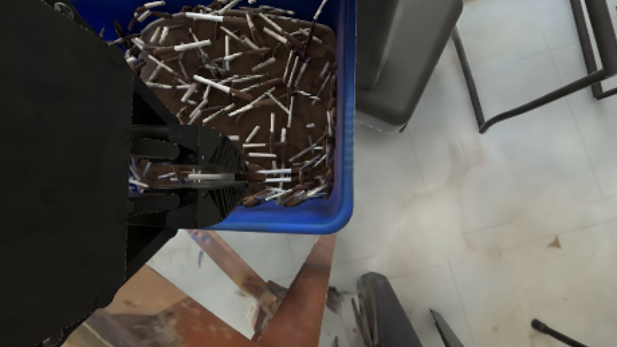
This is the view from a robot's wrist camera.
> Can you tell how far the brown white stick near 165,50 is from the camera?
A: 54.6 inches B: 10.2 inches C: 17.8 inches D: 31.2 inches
B
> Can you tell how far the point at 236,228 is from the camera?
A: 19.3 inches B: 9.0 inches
B
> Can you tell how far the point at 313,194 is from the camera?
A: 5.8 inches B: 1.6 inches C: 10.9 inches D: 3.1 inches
C
